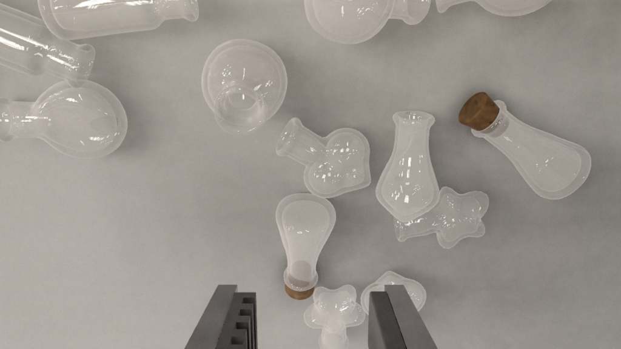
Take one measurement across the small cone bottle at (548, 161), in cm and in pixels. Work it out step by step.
True size ≈ 2.7 cm
Endpoints: (495, 118), (580, 186)
Size in pixels = √((580 − 495)² + (186 − 118)²) = 109 px
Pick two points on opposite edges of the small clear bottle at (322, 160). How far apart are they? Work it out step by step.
True size ≈ 2.4 cm
Endpoints: (275, 151), (369, 169)
Size in pixels = √((369 − 275)² + (169 − 151)²) = 96 px
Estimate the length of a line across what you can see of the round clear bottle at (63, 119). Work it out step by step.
True size ≈ 1.7 cm
Endpoints: (63, 80), (63, 153)
Size in pixels = 153 − 80 = 73 px
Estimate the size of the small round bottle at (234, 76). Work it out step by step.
True size ≈ 1.8 cm
Endpoints: (211, 52), (273, 115)
Size in pixels = √((273 − 211)² + (115 − 52)²) = 88 px
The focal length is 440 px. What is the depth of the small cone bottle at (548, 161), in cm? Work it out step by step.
Depth = focal length × true size ÷ size in pixels = 440 × 2.7 ÷ 109 = 10.9 cm
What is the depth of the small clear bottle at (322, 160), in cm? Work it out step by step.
Depth = focal length × true size ÷ size in pixels = 440 × 2.4 ÷ 96 = 11.0 cm
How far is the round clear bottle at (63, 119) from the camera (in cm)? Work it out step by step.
Depth = focal length × true size ÷ size in pixels = 440 × 1.7 ÷ 73 = 10.2 cm
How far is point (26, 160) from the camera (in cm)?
11.2
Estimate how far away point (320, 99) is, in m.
0.108
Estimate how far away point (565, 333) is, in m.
0.164
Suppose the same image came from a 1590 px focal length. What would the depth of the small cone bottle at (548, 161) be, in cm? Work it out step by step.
Depth = focal length × true size ÷ size in pixels = 1590 × 2.7 ÷ 109 = 39.4 cm
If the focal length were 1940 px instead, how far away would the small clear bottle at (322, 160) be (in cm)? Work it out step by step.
Depth = focal length × true size ÷ size in pixels = 1940 × 2.4 ÷ 96 = 48.5 cm
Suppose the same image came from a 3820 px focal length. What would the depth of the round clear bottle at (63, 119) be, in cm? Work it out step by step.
Depth = focal length × true size ÷ size in pixels = 3820 × 1.7 ÷ 73 = 89.0 cm
